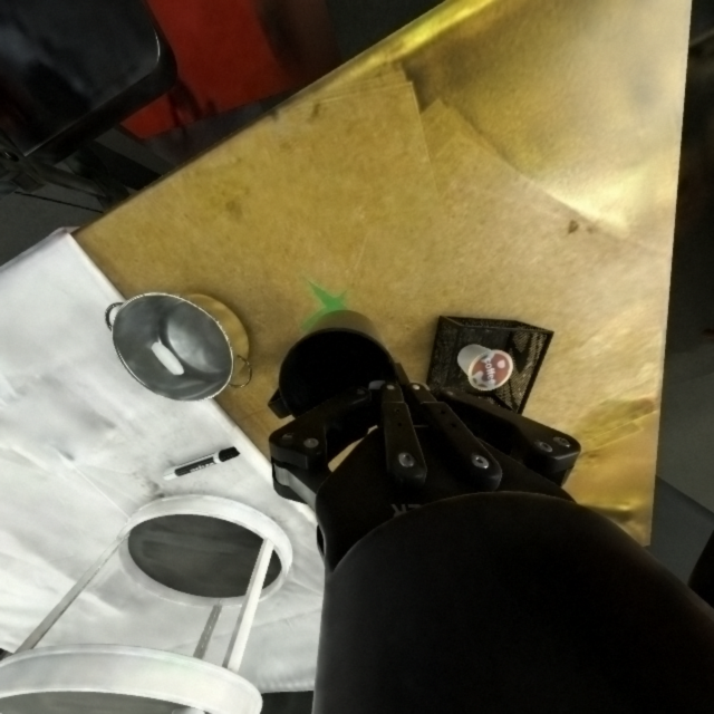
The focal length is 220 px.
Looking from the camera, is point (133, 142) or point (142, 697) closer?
point (142, 697)

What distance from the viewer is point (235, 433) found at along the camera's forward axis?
0.317 meters

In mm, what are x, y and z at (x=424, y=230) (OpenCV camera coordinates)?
(74, -139, 239)

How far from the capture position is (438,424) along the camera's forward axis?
9.0 cm

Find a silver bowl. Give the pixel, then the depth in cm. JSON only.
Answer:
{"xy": [212, 339], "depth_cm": 27.7}

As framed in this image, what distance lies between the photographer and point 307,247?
9.56 inches

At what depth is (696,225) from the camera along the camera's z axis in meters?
0.888

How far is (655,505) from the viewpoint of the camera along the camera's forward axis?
527 mm

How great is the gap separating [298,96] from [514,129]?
207 mm

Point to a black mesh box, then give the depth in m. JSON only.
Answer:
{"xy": [521, 362], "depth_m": 0.264}

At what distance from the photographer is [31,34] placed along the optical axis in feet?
0.580

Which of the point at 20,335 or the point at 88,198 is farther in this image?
the point at 88,198

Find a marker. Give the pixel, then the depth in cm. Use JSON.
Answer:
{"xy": [167, 473], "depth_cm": 33.6}

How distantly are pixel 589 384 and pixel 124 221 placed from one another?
2.016ft

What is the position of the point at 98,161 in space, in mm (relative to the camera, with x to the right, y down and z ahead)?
(-309, -234, 261)

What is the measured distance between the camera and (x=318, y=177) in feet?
0.724

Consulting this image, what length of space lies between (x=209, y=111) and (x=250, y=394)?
3.398ft

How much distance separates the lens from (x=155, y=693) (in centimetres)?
20.7

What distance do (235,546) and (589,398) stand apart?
0.636 metres

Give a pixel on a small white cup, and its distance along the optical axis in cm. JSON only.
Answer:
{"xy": [493, 367], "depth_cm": 24.8}

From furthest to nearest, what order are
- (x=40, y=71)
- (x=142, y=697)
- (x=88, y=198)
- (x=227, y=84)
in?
(x=88, y=198) → (x=227, y=84) → (x=142, y=697) → (x=40, y=71)
